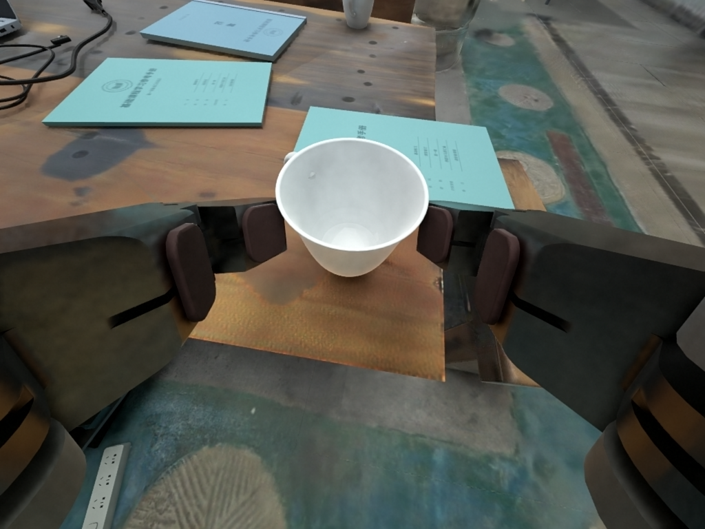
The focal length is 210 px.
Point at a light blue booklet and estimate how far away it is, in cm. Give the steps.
Position in the image: (204, 15)
Edge pixels: (162, 18), (292, 39)
Size in pixels = √((292 - 162)² + (39 - 18)²) = 132 px
Real size ≈ 29.9 cm
Depth = focal length × real size / size in pixels = 210 × 29.9 / 132 = 47.6 cm
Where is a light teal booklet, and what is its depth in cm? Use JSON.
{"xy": [211, 85], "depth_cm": 36.3}
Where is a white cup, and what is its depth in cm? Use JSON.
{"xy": [341, 217], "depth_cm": 19.4}
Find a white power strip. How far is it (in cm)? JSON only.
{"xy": [107, 501], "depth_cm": 57.8}
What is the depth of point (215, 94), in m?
0.349
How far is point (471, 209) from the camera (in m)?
0.104
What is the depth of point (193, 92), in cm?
34.8
